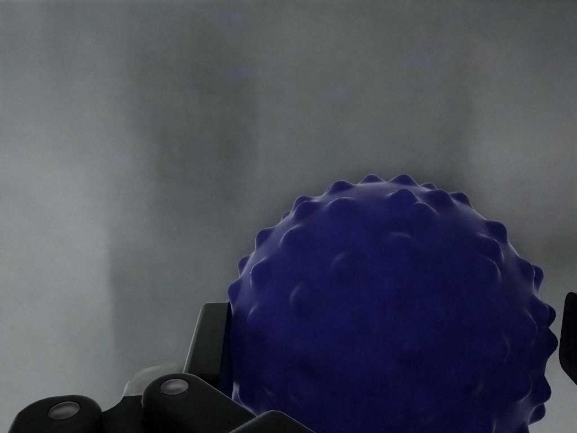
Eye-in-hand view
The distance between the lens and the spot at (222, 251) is 0.20 m.
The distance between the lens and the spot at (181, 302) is 0.20 m.
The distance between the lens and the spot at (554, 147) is 0.20 m.
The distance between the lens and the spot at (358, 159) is 0.19 m.
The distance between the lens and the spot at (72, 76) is 0.18 m.
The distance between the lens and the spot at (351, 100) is 0.19 m.
